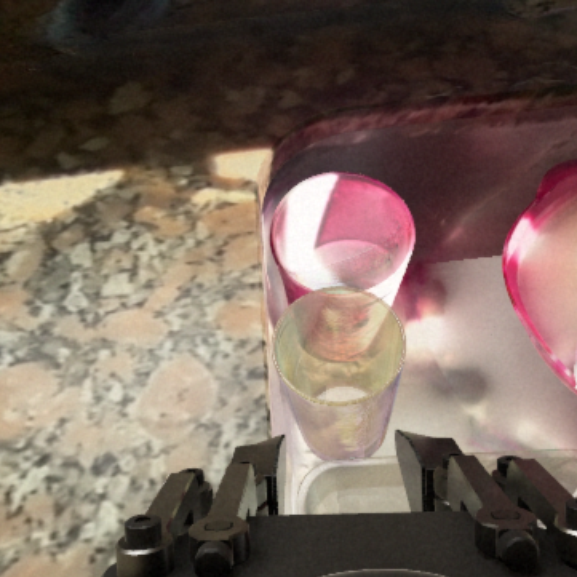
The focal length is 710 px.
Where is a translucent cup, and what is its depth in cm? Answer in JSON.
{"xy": [331, 409], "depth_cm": 35.1}
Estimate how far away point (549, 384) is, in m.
0.462
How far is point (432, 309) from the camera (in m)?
0.497
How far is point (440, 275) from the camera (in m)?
0.510
